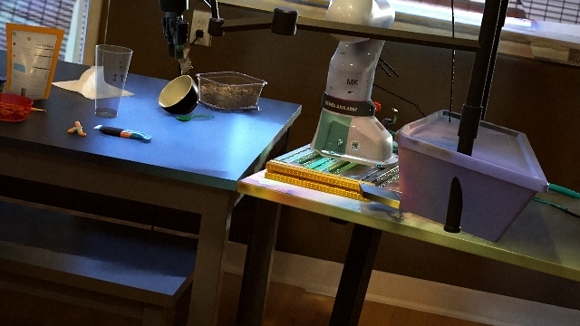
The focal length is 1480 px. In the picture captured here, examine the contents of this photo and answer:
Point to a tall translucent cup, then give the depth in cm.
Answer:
(111, 86), 372.2 cm

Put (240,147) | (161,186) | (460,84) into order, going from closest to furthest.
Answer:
(161,186) < (240,147) < (460,84)

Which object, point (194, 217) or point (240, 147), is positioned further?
point (194, 217)

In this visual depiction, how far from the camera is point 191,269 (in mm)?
3549

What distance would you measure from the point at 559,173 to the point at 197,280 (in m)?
1.749

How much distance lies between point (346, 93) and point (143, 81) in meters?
0.905

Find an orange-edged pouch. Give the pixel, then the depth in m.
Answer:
[33, 79], 3.779 m

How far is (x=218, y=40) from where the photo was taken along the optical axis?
4895mm

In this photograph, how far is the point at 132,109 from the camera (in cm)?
389.6

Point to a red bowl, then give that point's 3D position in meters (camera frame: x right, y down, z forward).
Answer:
[16, 106], at (-0.653, -0.135, 3.539)

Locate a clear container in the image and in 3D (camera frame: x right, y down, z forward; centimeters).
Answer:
(231, 98), at (-15.9, -17.6, 401.6)

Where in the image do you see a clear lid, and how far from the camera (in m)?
(212, 108), 4.022 m

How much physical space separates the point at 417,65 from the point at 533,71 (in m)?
0.372

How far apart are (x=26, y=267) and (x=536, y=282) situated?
2060 mm

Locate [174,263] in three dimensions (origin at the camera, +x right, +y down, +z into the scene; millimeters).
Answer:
(-279, 242, 3575)

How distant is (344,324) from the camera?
365.5cm

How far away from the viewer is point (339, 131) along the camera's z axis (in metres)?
3.563

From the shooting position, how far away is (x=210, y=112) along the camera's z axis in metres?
3.995

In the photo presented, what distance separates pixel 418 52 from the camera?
479.3 centimetres

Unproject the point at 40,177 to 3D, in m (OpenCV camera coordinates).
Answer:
(-0.586, 0.033, 3.473)

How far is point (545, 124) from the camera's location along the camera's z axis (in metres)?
4.776

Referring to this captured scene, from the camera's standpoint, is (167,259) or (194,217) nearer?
(167,259)
